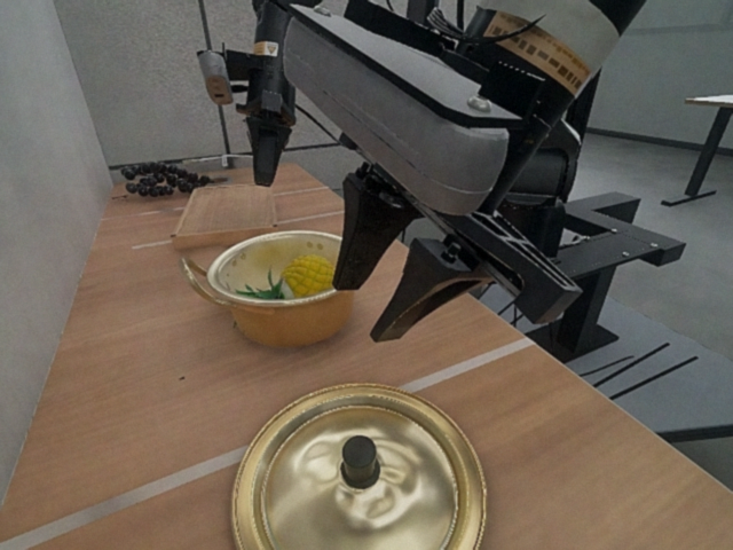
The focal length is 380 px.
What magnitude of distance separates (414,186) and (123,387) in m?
0.35

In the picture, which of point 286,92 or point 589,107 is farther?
point 589,107

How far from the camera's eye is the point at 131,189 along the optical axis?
784 millimetres

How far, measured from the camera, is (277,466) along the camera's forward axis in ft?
0.90

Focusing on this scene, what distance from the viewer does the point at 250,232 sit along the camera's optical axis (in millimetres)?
605

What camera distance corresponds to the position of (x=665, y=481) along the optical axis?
266 mm

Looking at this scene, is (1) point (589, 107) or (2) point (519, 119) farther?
(1) point (589, 107)

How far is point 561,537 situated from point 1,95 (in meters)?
0.64

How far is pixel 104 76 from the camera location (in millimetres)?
831

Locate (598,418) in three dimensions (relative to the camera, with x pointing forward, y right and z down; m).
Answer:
(0.312, 0.189, 0.117)

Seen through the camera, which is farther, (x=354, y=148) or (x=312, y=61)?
(x=354, y=148)

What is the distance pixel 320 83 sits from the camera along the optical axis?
0.14 meters

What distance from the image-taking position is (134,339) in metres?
0.41

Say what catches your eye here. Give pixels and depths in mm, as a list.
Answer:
- black grapes [187, 180]: 835 mm

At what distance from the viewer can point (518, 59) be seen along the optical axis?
0.15 m

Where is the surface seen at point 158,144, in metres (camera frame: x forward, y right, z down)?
(0.930, -0.504, -0.315)

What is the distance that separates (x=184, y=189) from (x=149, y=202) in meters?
0.08

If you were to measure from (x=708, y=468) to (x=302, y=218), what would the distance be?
50.82 inches
